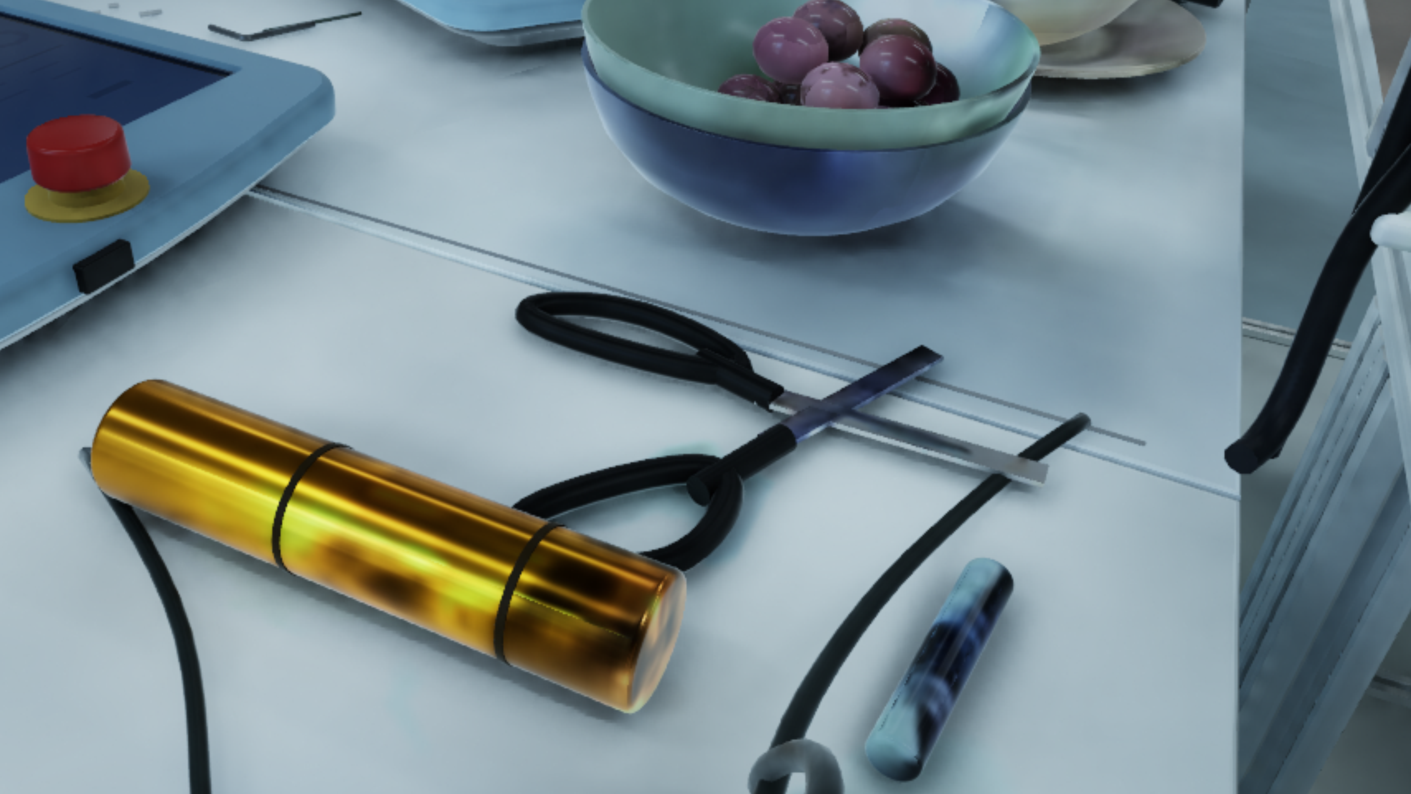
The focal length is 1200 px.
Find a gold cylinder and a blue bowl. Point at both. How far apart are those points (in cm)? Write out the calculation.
Gold cylinder: at (353, 537), depth ≈ 28.4 cm
Blue bowl: at (872, 187), depth ≈ 41.4 cm
Gap in the image plane ≈ 17.9 cm
Depth gap = 41.4 − 28.4 = 13.0 cm
Straight-line distance = √(gap in the image plane² + depth gap²) = √(17.9² + 13.0²) = 22.1 cm
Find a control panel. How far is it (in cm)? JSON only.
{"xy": [47, 129], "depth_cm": 38.7}
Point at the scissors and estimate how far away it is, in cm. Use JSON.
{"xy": [713, 476], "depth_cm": 33.5}
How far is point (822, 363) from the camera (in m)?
0.400
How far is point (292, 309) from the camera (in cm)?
41.6
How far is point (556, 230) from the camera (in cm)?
47.0
